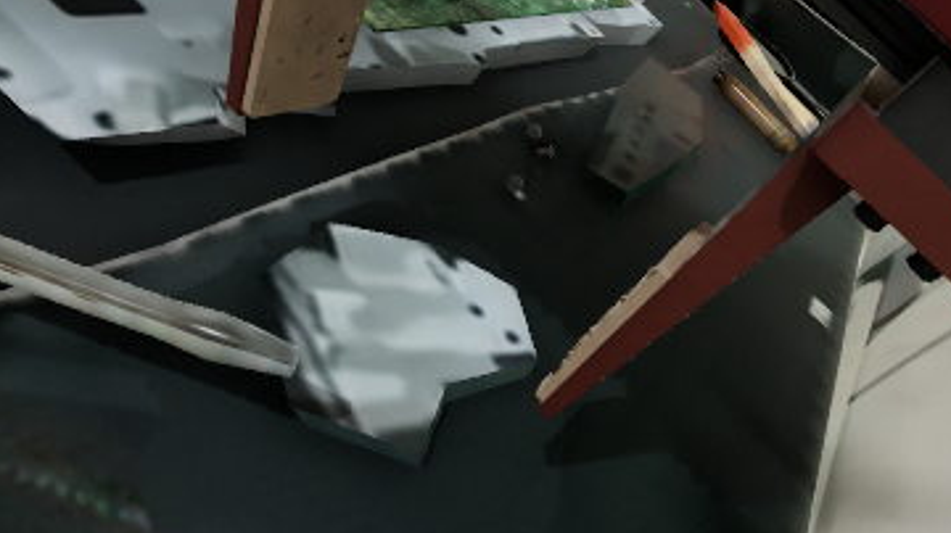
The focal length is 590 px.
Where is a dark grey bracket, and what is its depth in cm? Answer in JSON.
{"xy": [656, 127], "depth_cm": 28.2}
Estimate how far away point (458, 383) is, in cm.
14.2
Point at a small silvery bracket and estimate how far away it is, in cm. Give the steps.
Pixel: (365, 357)
Edge pixels: (311, 237), (446, 400)
Span in pixels = √((446 − 311)² + (400 − 237)²) = 212 px
True span ≈ 5.1 cm
Depth = focal length × true span ÷ span in pixels = 590 × 5.1 ÷ 212 = 14.2 cm
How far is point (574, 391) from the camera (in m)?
0.10
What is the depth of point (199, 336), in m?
0.09
